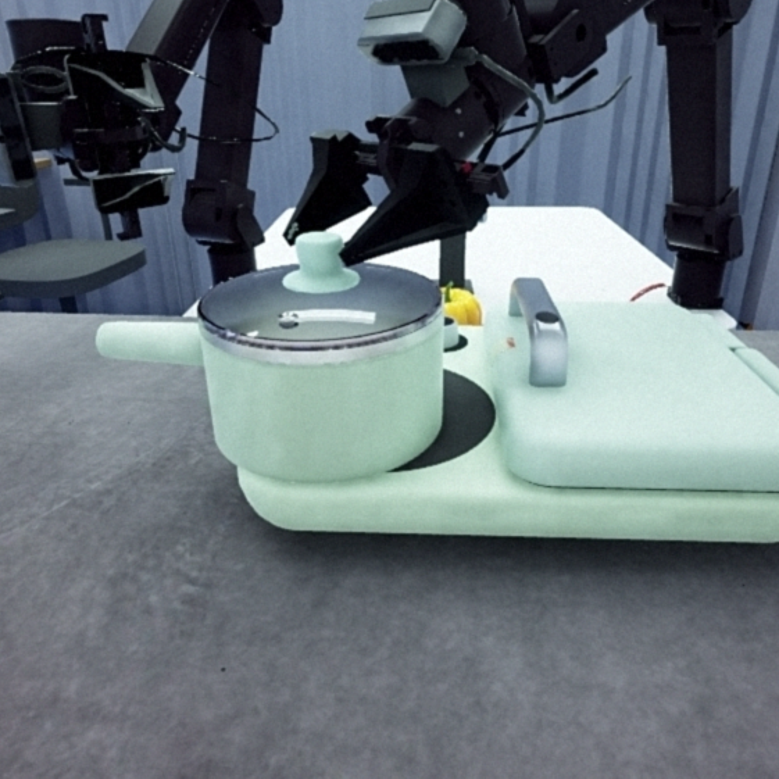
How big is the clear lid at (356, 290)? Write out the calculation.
Actual size ≈ 15.4 cm
Opposite edges: (208, 290), (441, 290)
Size in pixels = 441 - 208 = 233 px
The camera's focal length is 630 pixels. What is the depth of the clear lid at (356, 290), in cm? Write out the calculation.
Distance = focal length × actual size / size in pixels = 630 × 15.4 / 233 = 41.6 cm
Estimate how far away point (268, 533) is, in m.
0.42
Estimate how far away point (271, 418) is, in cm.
36.1
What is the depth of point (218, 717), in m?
0.30
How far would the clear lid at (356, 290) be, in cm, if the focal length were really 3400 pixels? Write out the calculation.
Distance = focal length × actual size / size in pixels = 3400 × 15.4 / 233 = 224.7 cm
